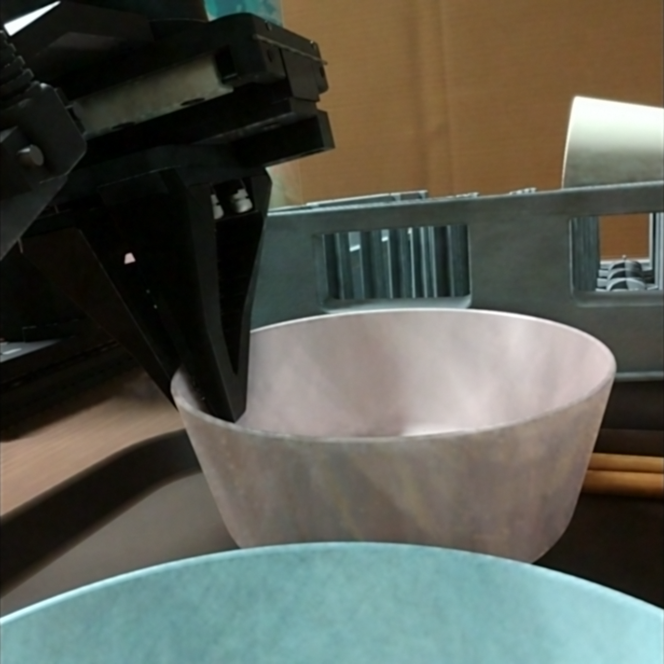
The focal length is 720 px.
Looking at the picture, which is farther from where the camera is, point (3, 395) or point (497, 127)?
point (497, 127)

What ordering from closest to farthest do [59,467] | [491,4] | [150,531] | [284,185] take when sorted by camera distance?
1. [150,531]
2. [59,467]
3. [491,4]
4. [284,185]

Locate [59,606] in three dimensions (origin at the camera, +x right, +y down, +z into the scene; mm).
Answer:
(-39, 39, 102)

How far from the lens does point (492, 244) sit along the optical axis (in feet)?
0.85

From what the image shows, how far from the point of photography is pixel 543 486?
0.16m

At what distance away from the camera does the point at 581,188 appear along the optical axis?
24.5cm

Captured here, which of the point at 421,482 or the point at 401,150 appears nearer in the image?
the point at 421,482

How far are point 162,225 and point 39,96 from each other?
0.06 meters

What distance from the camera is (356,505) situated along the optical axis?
5.96 inches

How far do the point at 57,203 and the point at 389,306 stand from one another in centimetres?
13.4

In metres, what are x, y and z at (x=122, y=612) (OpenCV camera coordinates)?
(-0.031, 0.041, 0.106)

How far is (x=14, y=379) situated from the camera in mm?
403

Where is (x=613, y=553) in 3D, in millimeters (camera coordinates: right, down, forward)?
(76, 60, 194)

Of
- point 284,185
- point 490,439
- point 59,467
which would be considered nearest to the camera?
point 490,439

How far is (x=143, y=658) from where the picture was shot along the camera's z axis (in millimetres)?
107

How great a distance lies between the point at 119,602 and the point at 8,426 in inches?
12.05

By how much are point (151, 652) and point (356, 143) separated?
0.89 m

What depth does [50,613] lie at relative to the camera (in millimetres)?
101

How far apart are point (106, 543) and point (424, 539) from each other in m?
0.12

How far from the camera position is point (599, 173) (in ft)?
1.76

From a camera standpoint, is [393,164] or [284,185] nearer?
[393,164]

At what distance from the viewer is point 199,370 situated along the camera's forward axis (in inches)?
7.87

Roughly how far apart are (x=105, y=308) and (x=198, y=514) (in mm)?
86
